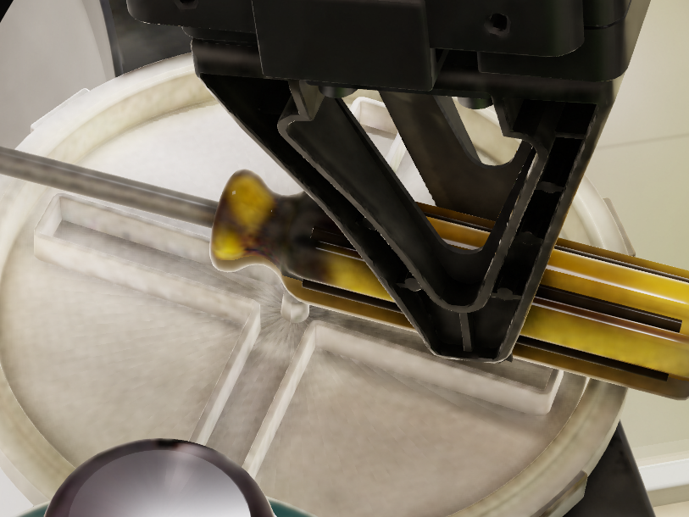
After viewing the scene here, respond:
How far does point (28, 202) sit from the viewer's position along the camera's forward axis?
0.47 m

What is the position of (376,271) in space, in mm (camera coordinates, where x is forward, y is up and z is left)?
(414, -2, -5)

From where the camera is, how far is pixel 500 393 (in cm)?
44.3

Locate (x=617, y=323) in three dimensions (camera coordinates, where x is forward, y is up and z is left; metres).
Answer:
(0.421, -0.010, -0.044)

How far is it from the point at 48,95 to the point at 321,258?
16.5 cm

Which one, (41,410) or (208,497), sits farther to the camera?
(41,410)

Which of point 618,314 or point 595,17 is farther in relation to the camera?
point 618,314

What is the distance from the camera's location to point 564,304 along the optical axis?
423 mm

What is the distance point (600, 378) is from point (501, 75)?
8.2cm

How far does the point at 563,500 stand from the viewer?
42.8 cm

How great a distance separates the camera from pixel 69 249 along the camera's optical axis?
0.46m

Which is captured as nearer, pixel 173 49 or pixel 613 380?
pixel 613 380

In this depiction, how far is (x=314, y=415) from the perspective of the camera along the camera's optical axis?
0.44 m

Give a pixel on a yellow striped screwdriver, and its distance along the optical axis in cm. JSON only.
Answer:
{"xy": [313, 275], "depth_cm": 42.9}

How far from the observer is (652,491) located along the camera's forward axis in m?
1.51

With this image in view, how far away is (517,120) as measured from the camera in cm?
37.4

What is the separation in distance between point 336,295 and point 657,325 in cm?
5.3
